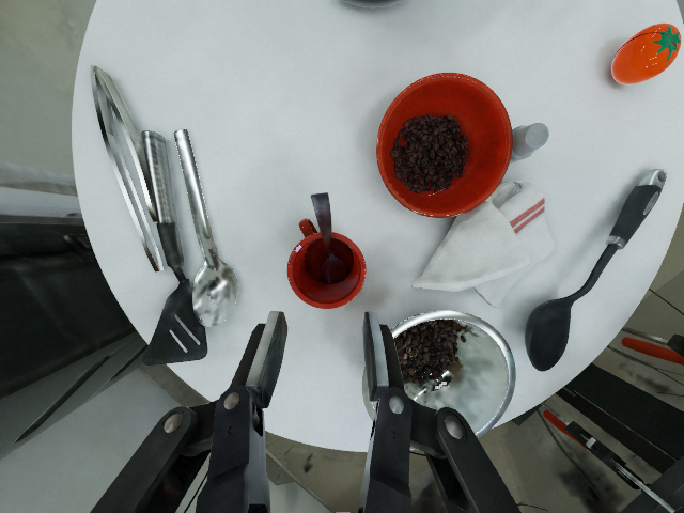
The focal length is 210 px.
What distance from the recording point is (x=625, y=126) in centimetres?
29.8

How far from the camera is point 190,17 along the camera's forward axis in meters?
0.271

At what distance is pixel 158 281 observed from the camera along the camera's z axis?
31.8 centimetres

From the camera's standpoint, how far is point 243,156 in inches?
11.62

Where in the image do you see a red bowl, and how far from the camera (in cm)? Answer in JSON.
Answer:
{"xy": [440, 94], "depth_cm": 25.4}

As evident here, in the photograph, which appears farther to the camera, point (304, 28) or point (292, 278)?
point (304, 28)

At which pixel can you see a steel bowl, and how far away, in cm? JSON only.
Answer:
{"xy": [487, 363], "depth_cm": 29.2}

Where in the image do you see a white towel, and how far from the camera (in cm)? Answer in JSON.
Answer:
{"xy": [515, 222], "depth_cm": 27.5}

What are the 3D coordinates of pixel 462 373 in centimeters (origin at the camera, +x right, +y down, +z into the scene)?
(19.0, 18.4, 32.3)

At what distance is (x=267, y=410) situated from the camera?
35.1 centimetres

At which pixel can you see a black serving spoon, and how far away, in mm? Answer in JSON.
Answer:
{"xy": [552, 347], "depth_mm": 318}

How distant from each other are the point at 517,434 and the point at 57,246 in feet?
7.076

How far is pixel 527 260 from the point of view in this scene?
0.826 feet

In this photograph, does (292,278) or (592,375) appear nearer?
(292,278)

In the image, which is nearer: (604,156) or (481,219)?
(481,219)

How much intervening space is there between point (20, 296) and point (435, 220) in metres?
0.778

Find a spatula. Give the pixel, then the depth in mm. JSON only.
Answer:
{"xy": [165, 212], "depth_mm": 281}

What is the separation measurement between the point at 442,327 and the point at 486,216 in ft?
0.575

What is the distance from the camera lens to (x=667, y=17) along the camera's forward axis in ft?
0.919

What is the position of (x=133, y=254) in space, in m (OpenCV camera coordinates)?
(-0.317, -0.002, 0.311)

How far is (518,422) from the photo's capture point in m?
1.122

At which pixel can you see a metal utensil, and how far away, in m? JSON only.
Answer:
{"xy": [332, 275], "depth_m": 0.309}

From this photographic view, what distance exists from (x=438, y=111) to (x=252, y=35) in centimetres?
26.9
